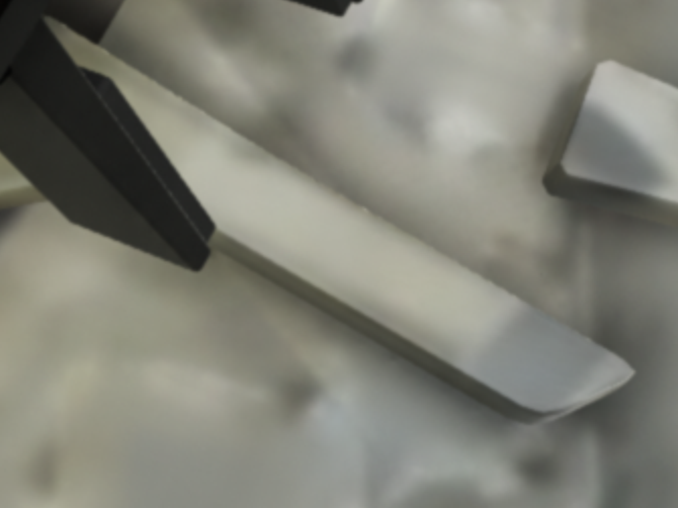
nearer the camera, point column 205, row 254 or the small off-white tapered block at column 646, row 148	point column 205, row 254
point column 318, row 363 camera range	40.5 cm
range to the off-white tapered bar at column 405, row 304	39.9 cm
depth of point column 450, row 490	40.3 cm
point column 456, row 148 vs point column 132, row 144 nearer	point column 132, row 144
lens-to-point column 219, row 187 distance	39.9 cm
